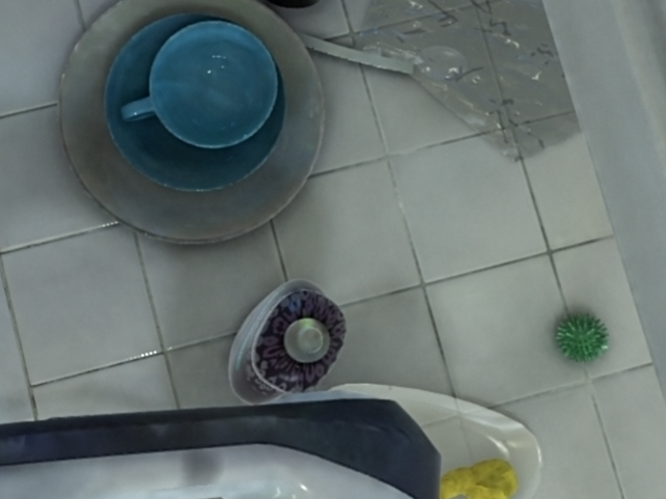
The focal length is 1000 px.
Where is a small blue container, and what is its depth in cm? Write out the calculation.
Location: (221, 83)
Edge pixels: (153, 63), (273, 105)
Size in the image = √((273 - 153)² + (105 - 63)²) = 127 px
True size ≈ 10.1 cm
Distance from the camera = focal length × true size / size in the image = 1000 × 10.1 / 127 = 79.5 cm
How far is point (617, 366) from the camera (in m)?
0.840
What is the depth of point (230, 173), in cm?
80.9
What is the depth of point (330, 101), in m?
0.859
